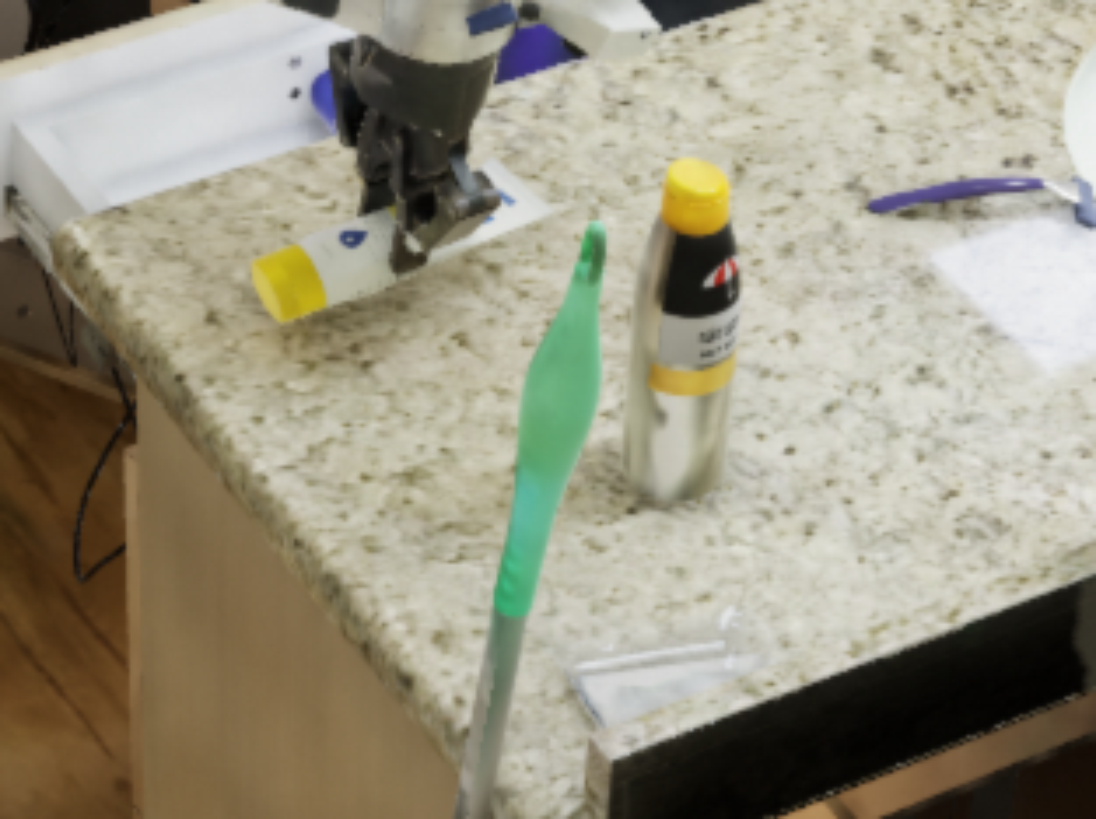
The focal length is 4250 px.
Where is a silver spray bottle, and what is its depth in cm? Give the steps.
Position in the image: (667, 428)
Endpoints: (626, 353), (735, 361)
Size in pixels = sqrt((735 - 626)**2 + (361 - 353)**2) = 109 px
True size ~ 5.4 cm
Distance = focal length * true size / size in pixels = 4250 * 5.4 / 109 = 210.6 cm
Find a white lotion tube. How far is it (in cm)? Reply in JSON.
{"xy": [344, 260], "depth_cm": 225.8}
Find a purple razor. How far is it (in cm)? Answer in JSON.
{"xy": [1080, 201], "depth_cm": 234.5}
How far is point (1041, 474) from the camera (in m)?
2.183
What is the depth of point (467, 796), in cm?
199.8
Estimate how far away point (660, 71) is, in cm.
246.4
